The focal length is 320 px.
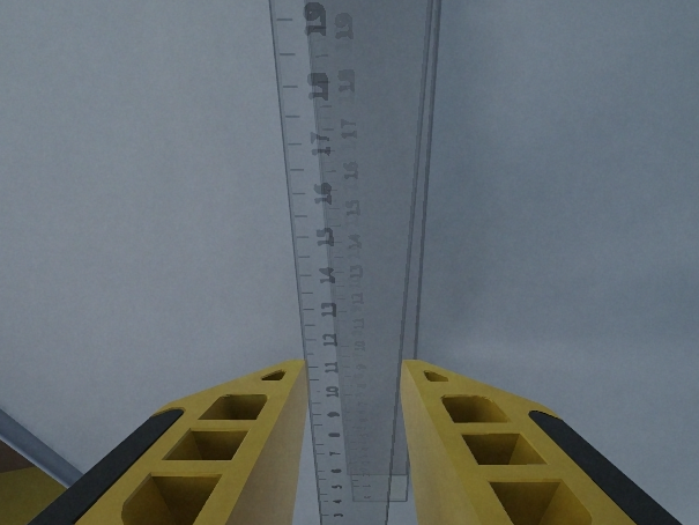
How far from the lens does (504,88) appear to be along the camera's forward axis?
7.3 cm

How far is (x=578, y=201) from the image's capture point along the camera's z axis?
0.280 ft

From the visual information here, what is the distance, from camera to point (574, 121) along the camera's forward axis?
0.08 meters

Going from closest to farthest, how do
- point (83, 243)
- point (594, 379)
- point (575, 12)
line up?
point (575, 12) < point (83, 243) < point (594, 379)

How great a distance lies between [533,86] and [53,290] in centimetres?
15.2

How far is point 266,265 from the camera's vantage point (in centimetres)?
9.8

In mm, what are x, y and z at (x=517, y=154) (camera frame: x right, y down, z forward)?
(43, -28, 80)

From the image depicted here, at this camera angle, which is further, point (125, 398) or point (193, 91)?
point (125, 398)

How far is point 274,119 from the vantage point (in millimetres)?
78

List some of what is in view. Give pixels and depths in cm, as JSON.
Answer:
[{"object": "stacked ruler", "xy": [341, 130], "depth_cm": 6.2}]

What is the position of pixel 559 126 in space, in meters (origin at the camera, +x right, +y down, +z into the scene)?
(0.052, -0.033, 0.076)

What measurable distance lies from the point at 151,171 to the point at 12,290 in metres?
0.07

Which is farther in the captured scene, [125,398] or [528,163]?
[125,398]

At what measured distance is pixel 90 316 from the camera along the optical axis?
0.11 metres

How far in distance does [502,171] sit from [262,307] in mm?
83

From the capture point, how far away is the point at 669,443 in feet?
0.44

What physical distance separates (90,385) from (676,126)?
207 millimetres

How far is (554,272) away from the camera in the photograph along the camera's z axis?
0.10m
